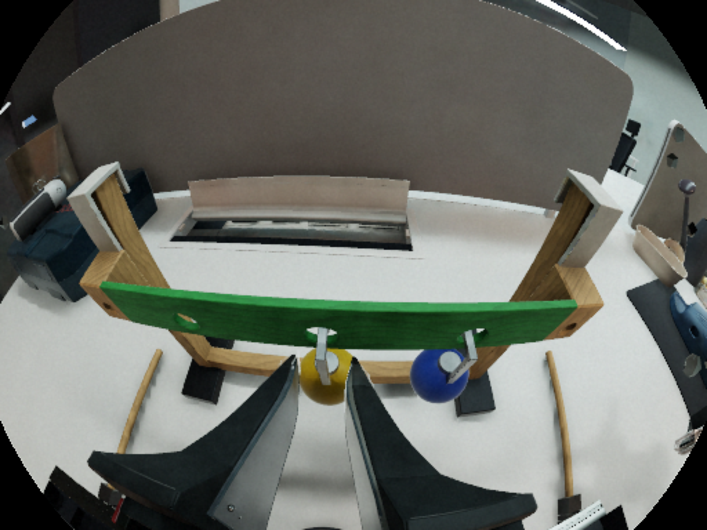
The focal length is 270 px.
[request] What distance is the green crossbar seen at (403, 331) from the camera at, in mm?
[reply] It's roughly 96 mm from the lens.
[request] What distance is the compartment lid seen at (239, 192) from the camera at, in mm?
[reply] It's roughly 395 mm from the lens.
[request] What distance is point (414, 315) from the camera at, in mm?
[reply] It's roughly 87 mm from the lens.
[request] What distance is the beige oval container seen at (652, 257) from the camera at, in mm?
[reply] It's roughly 320 mm from the lens.
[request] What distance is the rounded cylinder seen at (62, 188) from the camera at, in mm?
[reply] It's roughly 269 mm from the lens.
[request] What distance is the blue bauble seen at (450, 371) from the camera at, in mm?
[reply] It's roughly 118 mm from the lens.
